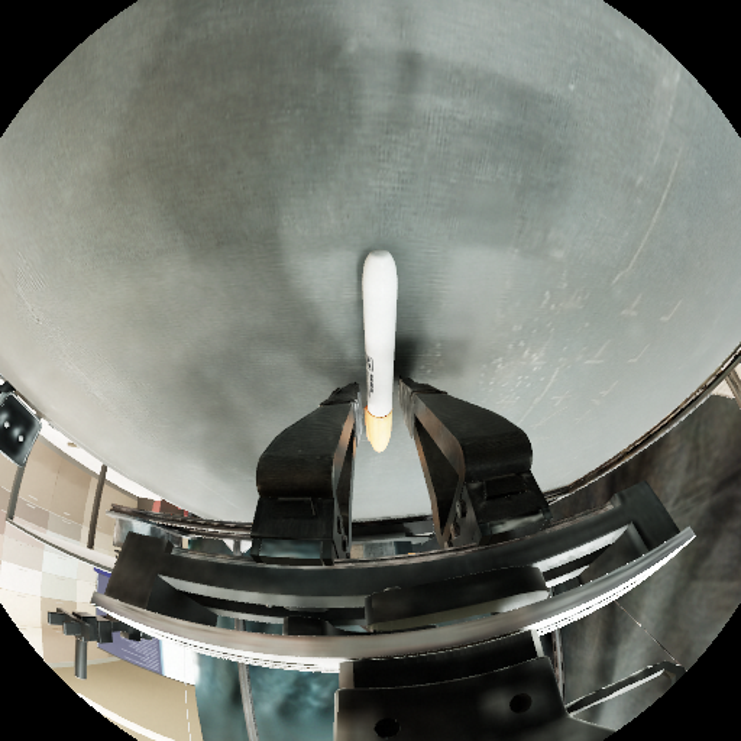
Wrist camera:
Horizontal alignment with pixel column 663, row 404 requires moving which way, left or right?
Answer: right
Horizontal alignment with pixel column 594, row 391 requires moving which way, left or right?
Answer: right
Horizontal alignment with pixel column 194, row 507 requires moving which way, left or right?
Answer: left
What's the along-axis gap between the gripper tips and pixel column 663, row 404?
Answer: 4.2 centimetres
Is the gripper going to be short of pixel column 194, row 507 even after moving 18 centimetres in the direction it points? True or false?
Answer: false
